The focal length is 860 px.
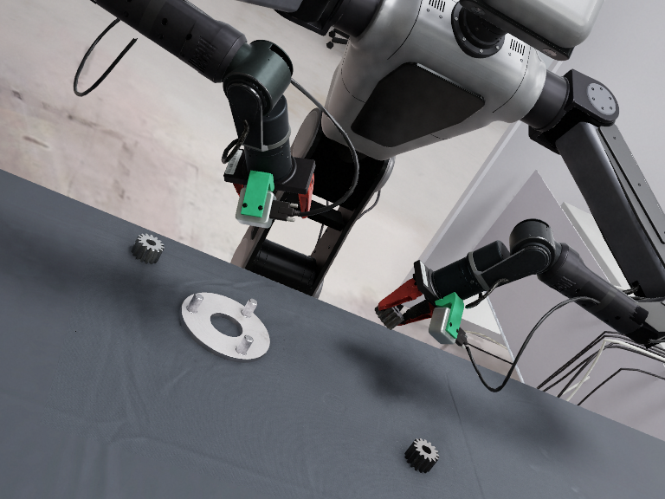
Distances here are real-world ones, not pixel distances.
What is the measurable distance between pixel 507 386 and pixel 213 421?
65.3 cm

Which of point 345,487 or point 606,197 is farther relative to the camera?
point 606,197

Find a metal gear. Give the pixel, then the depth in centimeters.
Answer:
(422, 457), 117.2 centimeters

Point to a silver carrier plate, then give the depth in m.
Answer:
(193, 307), 1.196 m

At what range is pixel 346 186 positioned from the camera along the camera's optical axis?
163.8 cm

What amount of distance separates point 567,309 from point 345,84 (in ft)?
5.185

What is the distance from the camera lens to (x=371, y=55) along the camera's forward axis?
4.175ft

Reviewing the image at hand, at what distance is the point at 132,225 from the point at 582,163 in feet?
2.342

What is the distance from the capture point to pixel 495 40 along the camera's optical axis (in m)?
1.230

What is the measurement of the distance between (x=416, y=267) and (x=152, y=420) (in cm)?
44.7

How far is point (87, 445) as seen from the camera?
0.919 m

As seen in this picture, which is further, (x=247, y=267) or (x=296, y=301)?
(x=247, y=267)

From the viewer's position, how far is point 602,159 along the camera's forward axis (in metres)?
1.331

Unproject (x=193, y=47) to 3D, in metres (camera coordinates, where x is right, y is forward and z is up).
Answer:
(-0.151, 0.934, 0.220)

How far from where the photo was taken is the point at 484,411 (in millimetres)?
1404

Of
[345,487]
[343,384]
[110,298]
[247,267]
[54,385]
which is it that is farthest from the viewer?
[247,267]

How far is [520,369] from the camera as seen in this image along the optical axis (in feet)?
9.146

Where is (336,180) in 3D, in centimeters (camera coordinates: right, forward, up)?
(0.7, 162.8, 13.1)

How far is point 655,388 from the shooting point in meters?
2.230
